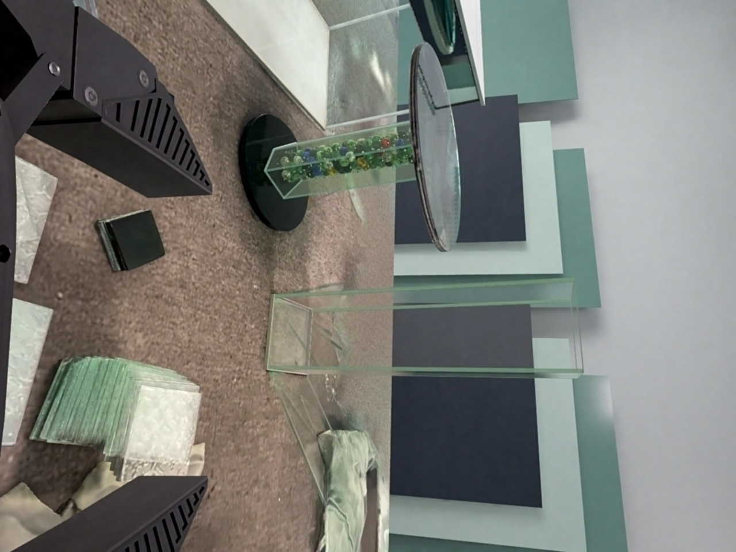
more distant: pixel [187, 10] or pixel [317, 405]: pixel [317, 405]
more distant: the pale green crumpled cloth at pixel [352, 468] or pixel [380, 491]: pixel [380, 491]
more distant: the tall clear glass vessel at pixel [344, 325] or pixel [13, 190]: the tall clear glass vessel at pixel [344, 325]
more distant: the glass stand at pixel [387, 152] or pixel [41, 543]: the glass stand at pixel [387, 152]
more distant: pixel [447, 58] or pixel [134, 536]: pixel [447, 58]
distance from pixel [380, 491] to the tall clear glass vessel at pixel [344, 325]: 0.618 m
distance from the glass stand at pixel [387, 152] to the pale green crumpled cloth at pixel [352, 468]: 0.564 m
